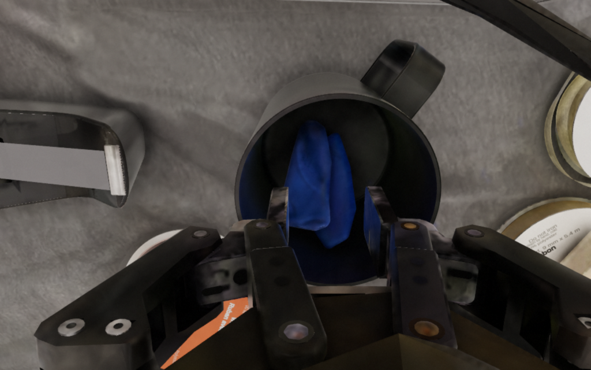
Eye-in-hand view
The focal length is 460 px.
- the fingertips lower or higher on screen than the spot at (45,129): lower
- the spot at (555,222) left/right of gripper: right
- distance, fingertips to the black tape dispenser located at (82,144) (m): 0.13
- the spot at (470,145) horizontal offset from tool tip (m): right 0.10
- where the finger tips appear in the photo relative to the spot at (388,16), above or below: below
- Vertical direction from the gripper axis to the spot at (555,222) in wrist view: down
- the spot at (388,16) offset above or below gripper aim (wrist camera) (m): up 0.08
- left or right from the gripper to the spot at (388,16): right
